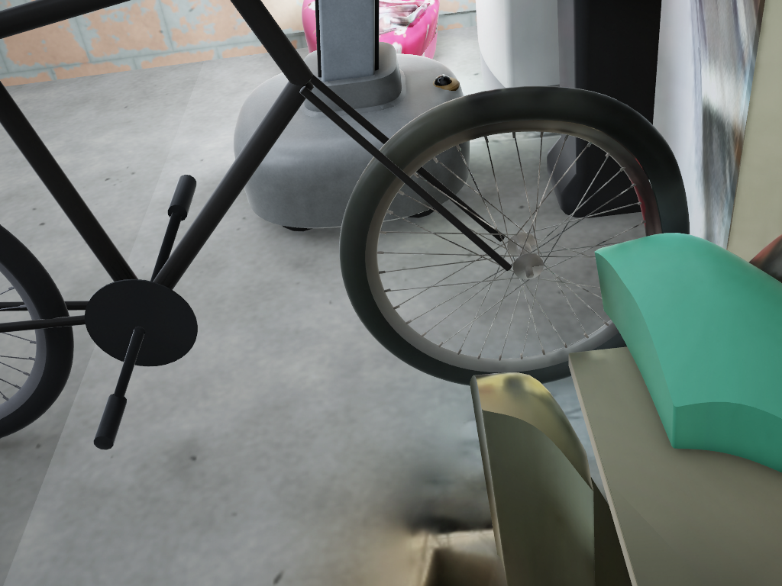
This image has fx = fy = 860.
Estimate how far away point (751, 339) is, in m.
0.859
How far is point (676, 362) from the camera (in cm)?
87.6
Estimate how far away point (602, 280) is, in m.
1.052
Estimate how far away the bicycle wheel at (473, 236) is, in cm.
134.4
